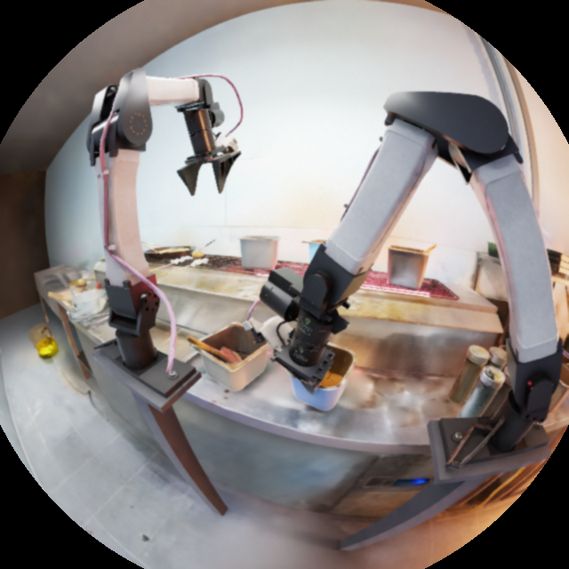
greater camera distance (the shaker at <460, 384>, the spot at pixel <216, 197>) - the spot at pixel <216, 197>
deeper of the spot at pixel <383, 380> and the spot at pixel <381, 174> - the spot at pixel <383, 380>
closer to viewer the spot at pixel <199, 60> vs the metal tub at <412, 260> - the metal tub at <412, 260>
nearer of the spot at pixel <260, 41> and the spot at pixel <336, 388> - the spot at pixel <336, 388>
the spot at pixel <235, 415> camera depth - 42.3 centimeters
